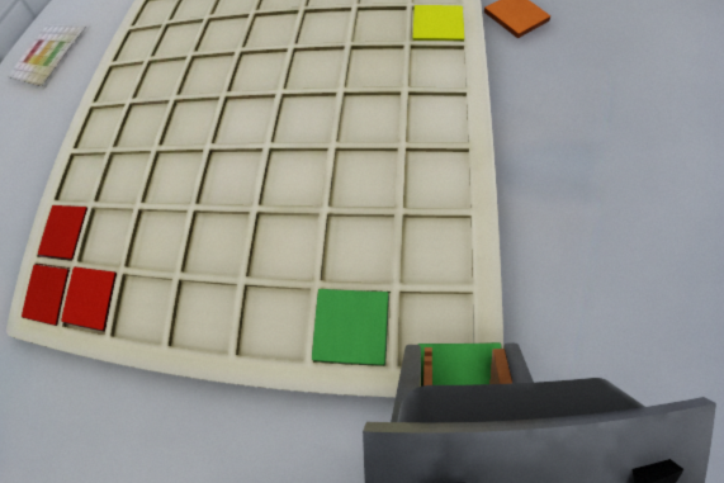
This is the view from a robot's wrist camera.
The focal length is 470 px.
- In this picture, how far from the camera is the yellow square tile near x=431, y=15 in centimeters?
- 22.0 centimeters
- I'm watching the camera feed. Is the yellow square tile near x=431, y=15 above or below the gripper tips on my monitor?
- above
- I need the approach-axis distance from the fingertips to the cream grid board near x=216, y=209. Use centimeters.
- 6.0 centimeters
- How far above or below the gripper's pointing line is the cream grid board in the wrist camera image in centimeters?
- up 2.5 centimeters
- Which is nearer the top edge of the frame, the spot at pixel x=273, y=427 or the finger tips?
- the finger tips
